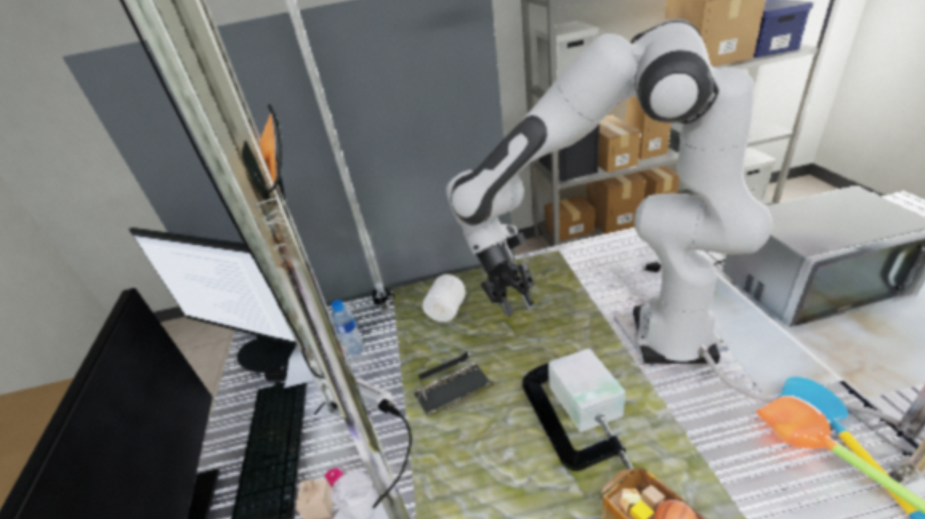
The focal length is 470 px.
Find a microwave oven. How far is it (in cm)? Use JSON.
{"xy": [821, 255], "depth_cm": 122.6}
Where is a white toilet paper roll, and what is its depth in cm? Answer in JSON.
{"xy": [448, 292], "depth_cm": 140.0}
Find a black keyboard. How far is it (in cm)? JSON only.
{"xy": [282, 430], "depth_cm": 118.7}
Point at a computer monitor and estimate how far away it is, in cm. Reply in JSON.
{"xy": [140, 449], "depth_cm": 88.6}
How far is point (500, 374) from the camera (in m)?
1.248
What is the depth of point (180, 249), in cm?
123.6
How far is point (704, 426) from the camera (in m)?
1.037
